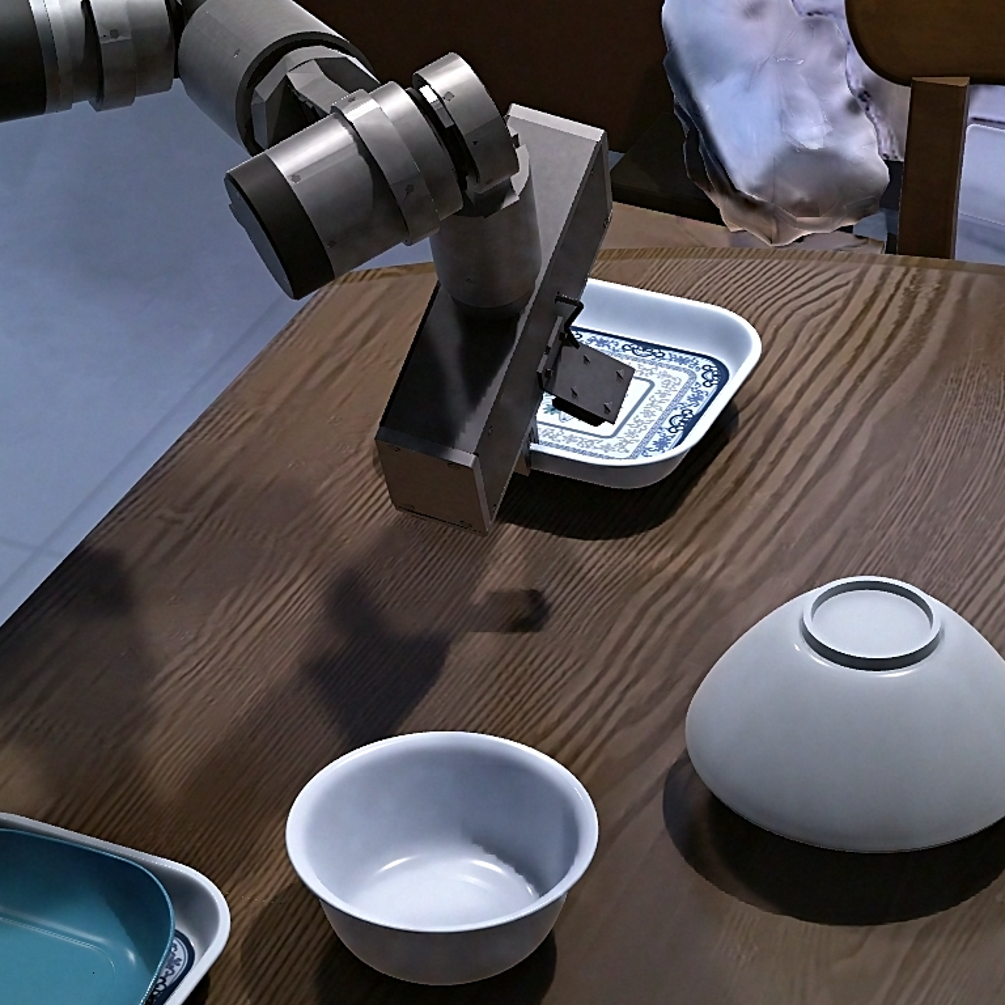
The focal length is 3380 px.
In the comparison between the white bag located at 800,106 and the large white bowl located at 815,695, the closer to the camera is the large white bowl.
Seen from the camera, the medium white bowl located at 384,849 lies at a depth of 1.3 meters.
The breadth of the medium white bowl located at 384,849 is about 0.1 meters.
